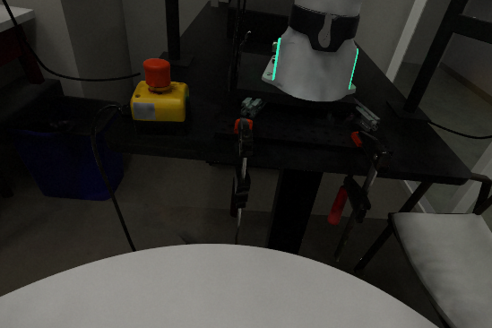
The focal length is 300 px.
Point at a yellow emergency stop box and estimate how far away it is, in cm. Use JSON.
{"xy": [151, 104], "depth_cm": 44.2}
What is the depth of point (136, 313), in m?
0.395
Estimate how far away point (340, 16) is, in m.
0.467
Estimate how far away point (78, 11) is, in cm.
139.1
